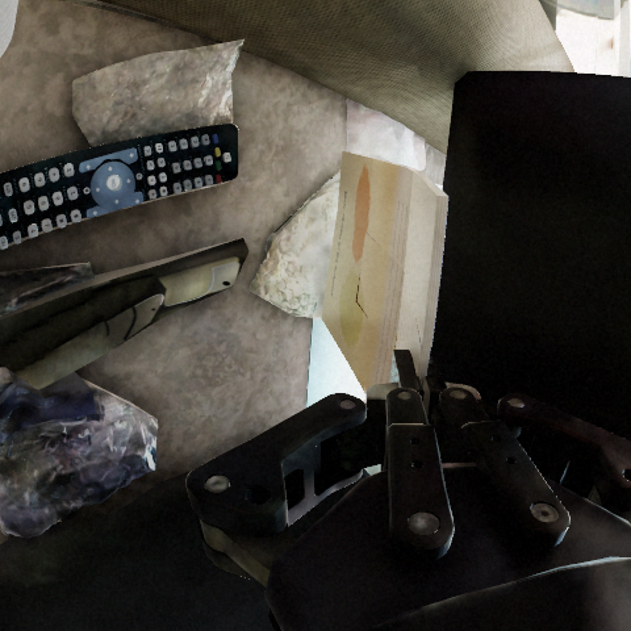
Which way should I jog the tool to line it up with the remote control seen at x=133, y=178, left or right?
left
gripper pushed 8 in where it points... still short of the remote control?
no
